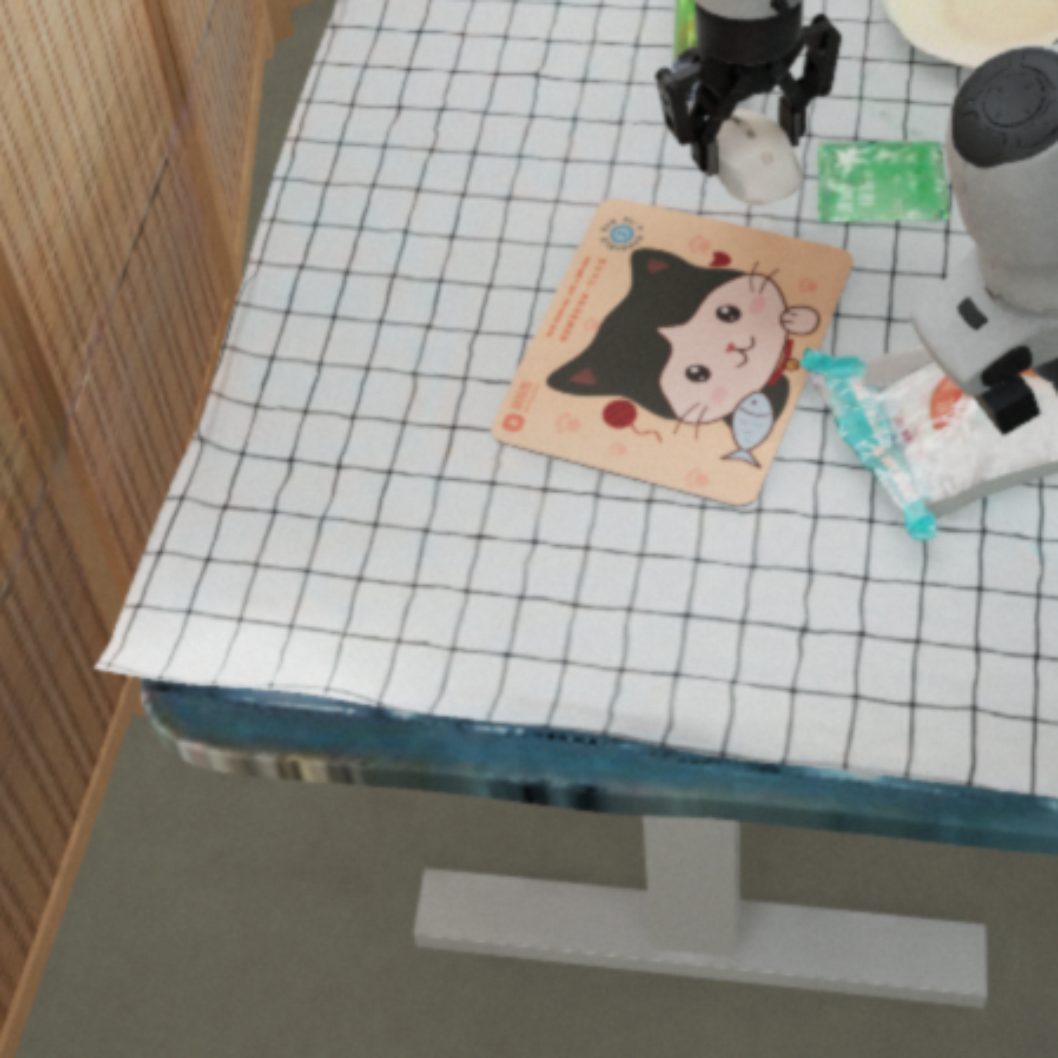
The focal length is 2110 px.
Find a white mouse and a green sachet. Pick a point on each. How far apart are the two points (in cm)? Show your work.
White mouse: pixel (752, 173), depth: about 155.2 cm
Green sachet: pixel (898, 170), depth: about 168.1 cm
Offset in the image plane: about 13.9 cm
Depth offset = 168.1 - 155.2 = 12.9 cm
Total distance = sqrt(offset in the image plane^2 + depth offset^2) = sqrt(13.9^2 + 12.9^2) = 19.0 cm
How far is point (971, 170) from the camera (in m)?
1.098
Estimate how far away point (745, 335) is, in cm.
159.0
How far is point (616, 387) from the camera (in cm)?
157.2
